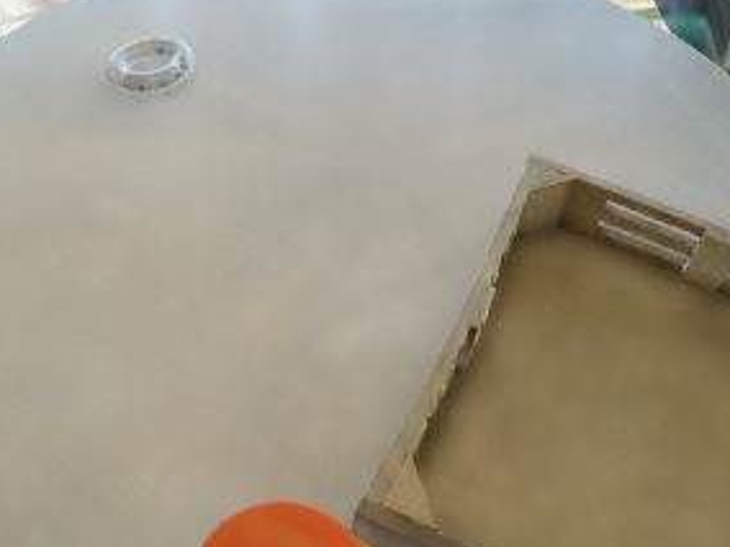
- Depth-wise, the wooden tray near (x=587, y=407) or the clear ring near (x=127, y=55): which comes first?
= wooden tray
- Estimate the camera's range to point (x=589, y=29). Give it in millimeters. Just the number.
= 683
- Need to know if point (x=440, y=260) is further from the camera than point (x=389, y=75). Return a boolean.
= False
